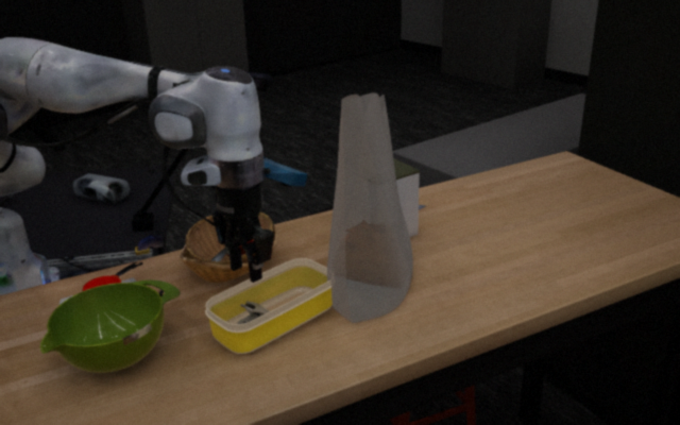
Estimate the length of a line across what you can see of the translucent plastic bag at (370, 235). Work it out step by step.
Actual size ≈ 40.5 cm
Edges: (370, 93), (370, 319)
Size in the image = 319 - 93 = 226 px
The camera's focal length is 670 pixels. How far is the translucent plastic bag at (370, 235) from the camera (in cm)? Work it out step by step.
Distance = focal length * actual size / size in the image = 670 * 40.5 / 226 = 120.1 cm
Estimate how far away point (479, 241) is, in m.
1.490
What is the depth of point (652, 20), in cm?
181.7
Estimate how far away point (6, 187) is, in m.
1.469
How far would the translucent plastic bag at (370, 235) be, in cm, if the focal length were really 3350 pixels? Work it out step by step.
Distance = focal length * actual size / size in the image = 3350 * 40.5 / 226 = 600.3 cm
